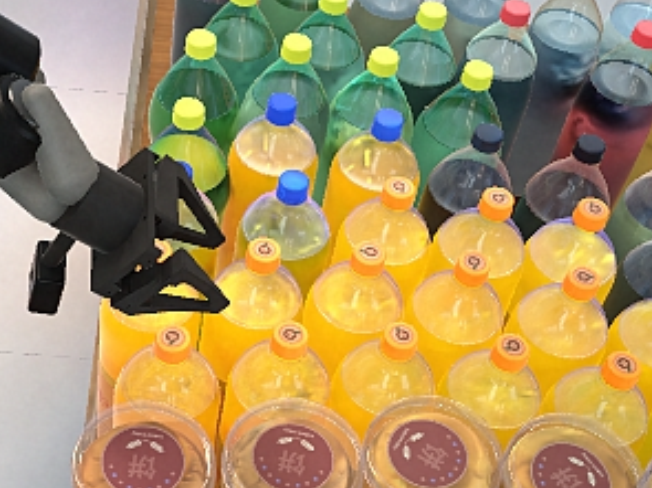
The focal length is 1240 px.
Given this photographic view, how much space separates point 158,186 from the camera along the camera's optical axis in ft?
2.922

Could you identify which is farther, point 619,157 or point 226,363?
point 619,157

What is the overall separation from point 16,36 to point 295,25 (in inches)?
25.61

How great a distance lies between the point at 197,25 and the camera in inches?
57.97

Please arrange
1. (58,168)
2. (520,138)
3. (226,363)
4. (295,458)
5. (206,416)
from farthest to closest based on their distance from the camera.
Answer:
1. (520,138)
2. (226,363)
3. (206,416)
4. (295,458)
5. (58,168)

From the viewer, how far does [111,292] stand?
87.1cm

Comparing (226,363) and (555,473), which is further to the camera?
(226,363)

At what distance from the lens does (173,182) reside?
0.905 metres

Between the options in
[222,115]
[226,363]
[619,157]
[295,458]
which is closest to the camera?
[295,458]

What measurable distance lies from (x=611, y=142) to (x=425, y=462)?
60.6 centimetres

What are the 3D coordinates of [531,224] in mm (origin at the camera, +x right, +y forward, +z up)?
(214, 1320, 21)

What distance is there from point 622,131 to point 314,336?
50.3 centimetres

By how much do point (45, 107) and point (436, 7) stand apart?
659 millimetres

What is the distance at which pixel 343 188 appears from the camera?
1282 millimetres

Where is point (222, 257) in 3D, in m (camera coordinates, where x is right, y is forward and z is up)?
(-0.117, 1.387, -0.015)

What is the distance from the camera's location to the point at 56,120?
82.9cm

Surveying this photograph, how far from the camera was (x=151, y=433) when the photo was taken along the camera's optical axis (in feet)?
3.212

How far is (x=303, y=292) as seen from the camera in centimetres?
123.4

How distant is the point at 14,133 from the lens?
81.8 centimetres

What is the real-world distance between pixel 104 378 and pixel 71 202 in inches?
14.75

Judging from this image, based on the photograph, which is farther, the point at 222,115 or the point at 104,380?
the point at 222,115

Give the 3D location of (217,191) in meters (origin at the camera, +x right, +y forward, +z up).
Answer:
(-0.111, 1.270, 0.055)

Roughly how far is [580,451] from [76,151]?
487mm
